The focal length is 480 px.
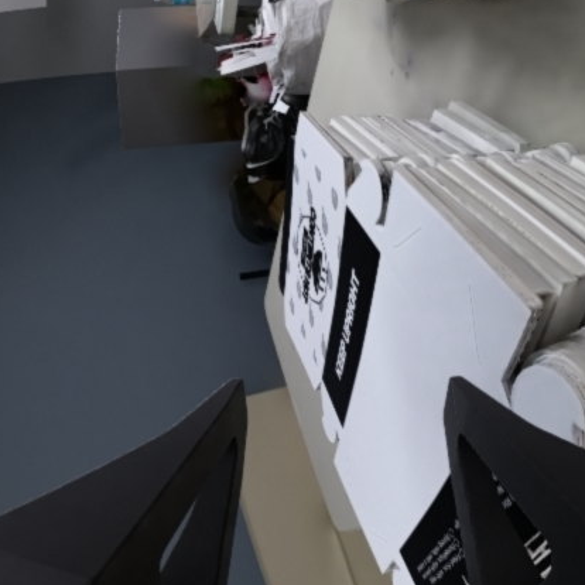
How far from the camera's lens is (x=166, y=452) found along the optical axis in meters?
0.075

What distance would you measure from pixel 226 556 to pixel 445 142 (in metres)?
0.300

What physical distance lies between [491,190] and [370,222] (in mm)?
70

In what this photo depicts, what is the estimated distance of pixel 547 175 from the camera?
8.50 inches

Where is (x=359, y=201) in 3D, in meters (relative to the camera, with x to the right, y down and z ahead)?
(0.037, -0.051, 0.262)

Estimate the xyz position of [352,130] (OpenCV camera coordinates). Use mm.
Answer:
(43, -115, 326)

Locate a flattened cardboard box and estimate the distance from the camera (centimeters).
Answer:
[382, 335], 26.0 centimeters

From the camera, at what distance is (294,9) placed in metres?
1.066

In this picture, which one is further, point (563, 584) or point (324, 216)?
point (324, 216)

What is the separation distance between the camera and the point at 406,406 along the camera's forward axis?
24.2 cm

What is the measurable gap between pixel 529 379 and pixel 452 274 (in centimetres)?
5.4

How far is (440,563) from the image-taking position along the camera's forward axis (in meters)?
0.222

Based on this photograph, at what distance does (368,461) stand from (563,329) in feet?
0.588

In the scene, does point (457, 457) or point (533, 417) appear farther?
point (533, 417)

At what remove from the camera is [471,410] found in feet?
0.307

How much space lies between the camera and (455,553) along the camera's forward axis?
206 mm

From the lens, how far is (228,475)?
103 millimetres
